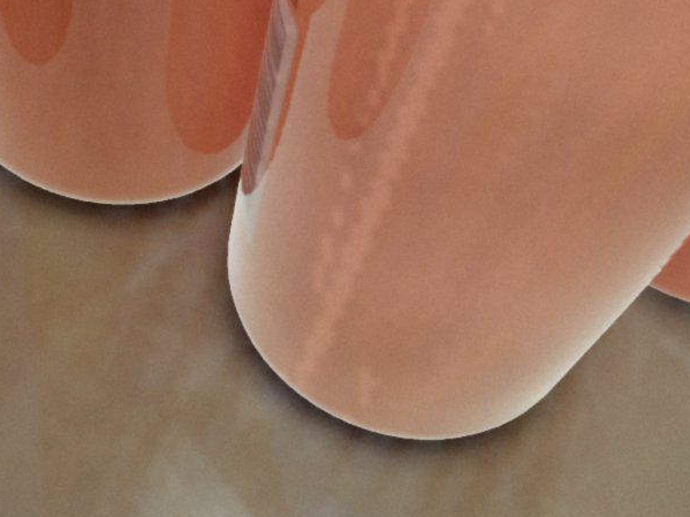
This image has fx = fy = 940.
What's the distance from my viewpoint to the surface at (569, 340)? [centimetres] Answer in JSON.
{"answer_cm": 12}
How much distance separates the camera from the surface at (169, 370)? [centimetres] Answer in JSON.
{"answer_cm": 15}
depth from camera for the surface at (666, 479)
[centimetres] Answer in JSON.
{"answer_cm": 15}
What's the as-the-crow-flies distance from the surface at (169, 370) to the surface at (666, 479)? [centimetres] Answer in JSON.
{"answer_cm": 8}
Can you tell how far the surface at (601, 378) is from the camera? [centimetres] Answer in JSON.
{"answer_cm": 16}
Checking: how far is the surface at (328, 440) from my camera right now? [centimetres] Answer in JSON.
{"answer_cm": 14}
